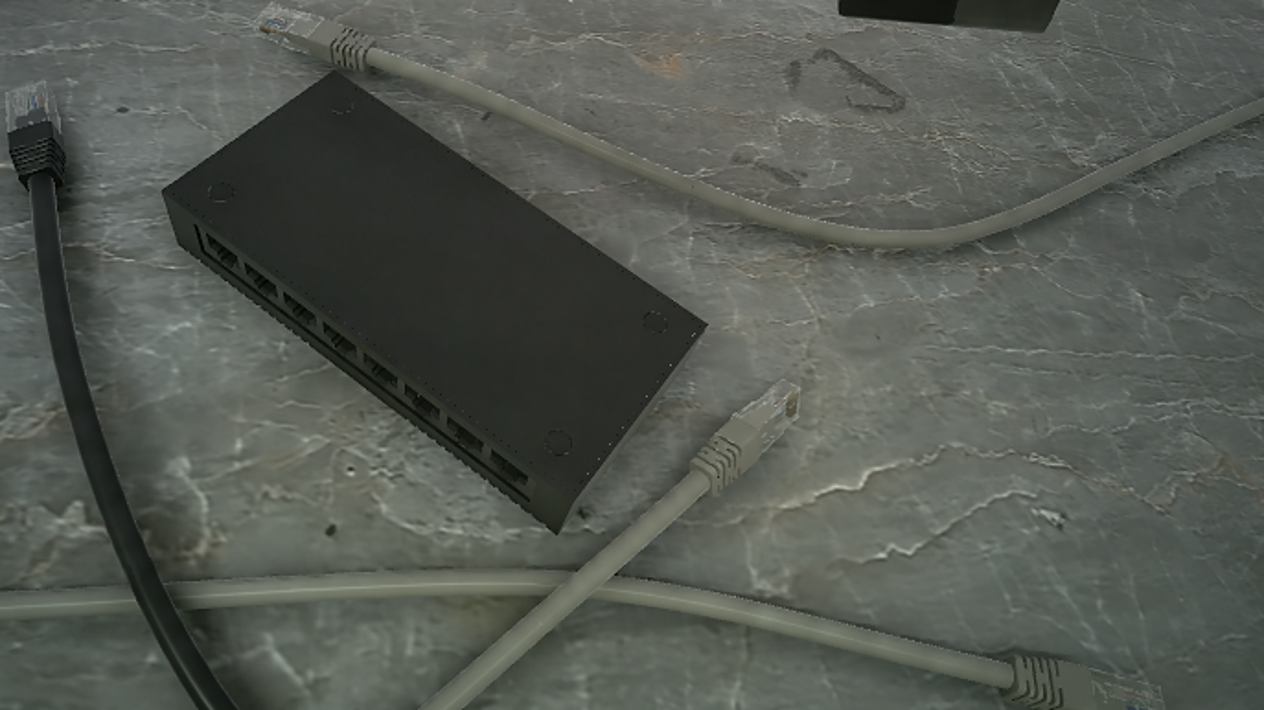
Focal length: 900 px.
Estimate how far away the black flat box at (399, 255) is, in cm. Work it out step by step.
Actual size ≈ 14.1 cm
Opposite edges: (240, 136), (635, 432)
Size in the image = √((635 - 240)² + (432 - 136)²) = 494 px
Depth = focal length × actual size / size in the image = 900 × 14.1 / 494 = 25.7 cm
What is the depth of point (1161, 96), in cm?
39.8
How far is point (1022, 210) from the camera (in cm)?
33.1
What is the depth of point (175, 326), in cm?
25.3
